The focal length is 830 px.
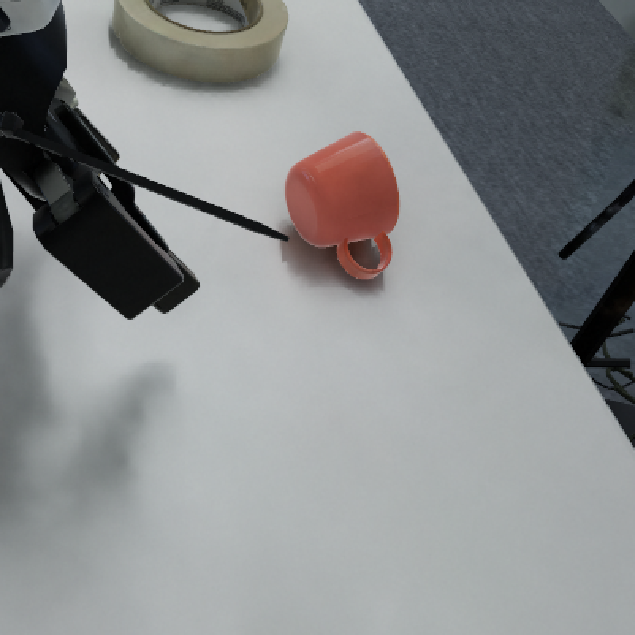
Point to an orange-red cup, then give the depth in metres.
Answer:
[358,200], 0.431 metres

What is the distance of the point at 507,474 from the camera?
0.39 meters

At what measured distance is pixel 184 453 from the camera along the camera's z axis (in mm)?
351

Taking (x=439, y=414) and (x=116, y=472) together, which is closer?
(x=116, y=472)

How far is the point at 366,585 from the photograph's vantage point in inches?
13.15

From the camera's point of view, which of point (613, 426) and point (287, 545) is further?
point (613, 426)

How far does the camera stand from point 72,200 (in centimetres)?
27.0

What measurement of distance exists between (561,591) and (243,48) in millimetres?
364

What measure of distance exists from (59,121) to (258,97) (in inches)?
10.16

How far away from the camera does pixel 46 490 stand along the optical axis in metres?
0.32

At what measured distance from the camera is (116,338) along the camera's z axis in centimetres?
38.2

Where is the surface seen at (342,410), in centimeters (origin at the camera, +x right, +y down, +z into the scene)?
(1.1, 4.4, 39.0)

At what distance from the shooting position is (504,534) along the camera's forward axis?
1.209ft

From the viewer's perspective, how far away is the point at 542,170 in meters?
1.95

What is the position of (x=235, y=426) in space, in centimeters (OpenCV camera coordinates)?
(-3.7, 4.9, 36.7)

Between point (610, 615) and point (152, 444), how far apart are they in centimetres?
20.3

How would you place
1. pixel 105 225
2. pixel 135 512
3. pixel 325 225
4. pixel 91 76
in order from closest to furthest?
pixel 105 225 < pixel 135 512 < pixel 325 225 < pixel 91 76
